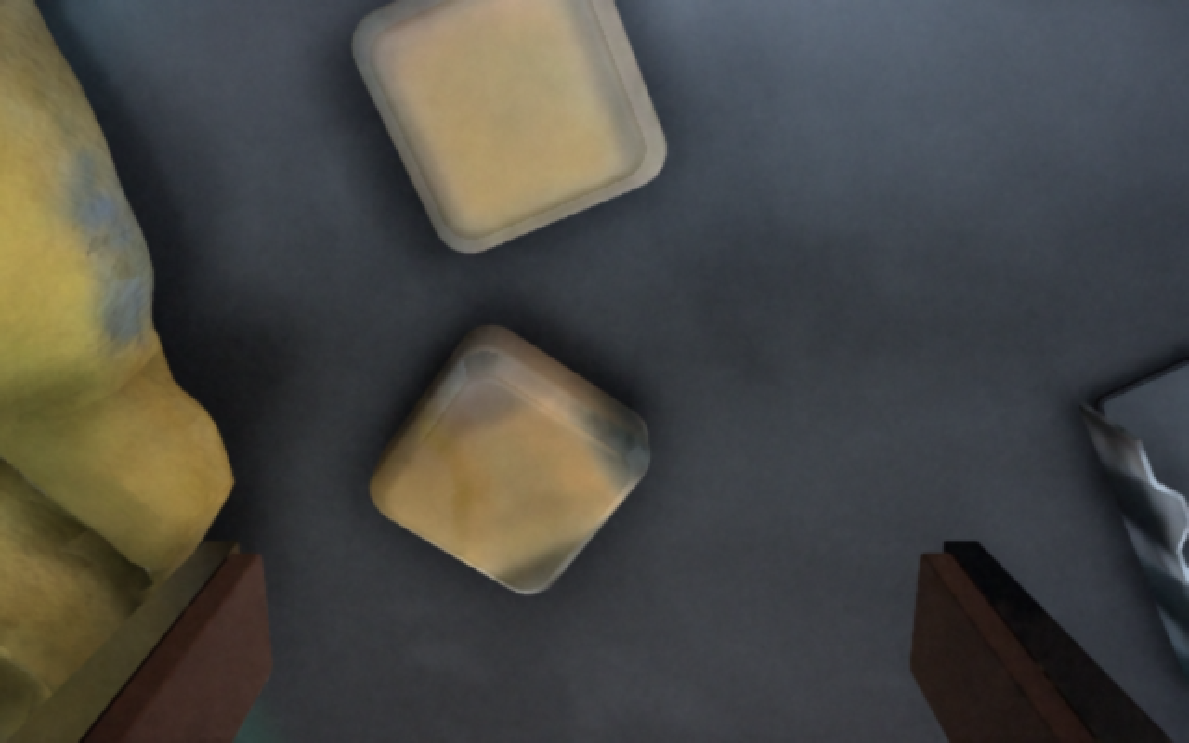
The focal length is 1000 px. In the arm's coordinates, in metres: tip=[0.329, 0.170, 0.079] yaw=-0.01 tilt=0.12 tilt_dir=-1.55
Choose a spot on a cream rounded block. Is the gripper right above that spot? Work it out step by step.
Cream rounded block: at (556, 110)
Spot straight below the gripper: (591, 462)
Gap right in the image ≈ -0.004 m
Gap up in the image ≈ 0.050 m
Image right, in the arm's axes = (cos(yaw), sin(yaw)) = (cos(-0.01), sin(-0.01)) = (1.000, -0.010)
Image up, in the arm's axes = (-sin(yaw), cos(yaw)) = (0.010, 1.000)
Move = gap right · image right + gap up · image up = -0.004 · (1.000, -0.010) + 0.050 · (0.010, 1.000) = (-0.004, 0.050) m
Goal = tip + move = (0.329, 0.170) + (-0.004, 0.050) = (0.325, 0.220) m
Length of the move = √((-0.004)² + 0.050²) = 0.050 m
Lined up (within 0.02 m)? 0.050 ≥ 0.02, so no
